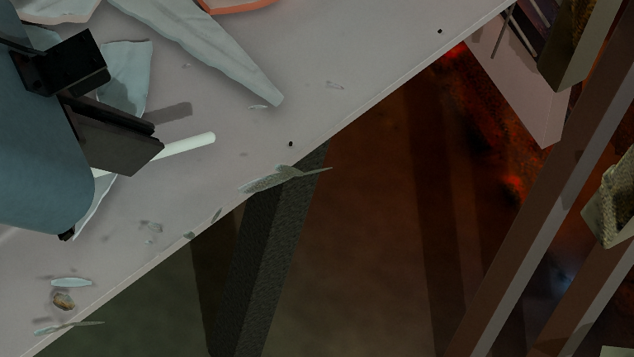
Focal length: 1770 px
**Question:** Which is more close to camera, point 590,91 or the off-white stick located at 196,140?
**Answer:** the off-white stick located at 196,140

**Question:** What's the additional depth of point 351,320 compared with the leaf-shaped cutout located at 213,40?
**Answer:** around 0.8 m

**Question:** what is distance between the off-white stick located at 196,140 and the leaf-shaped cutout located at 213,40
**Answer:** around 0.1 m

**Question:** Check which of point 206,75 and point 376,168 is farther from the camera.
**Answer:** point 376,168

**Question:** Tell me which of point 389,295 and point 176,121 sits nearer to the lens.
**Answer:** point 176,121

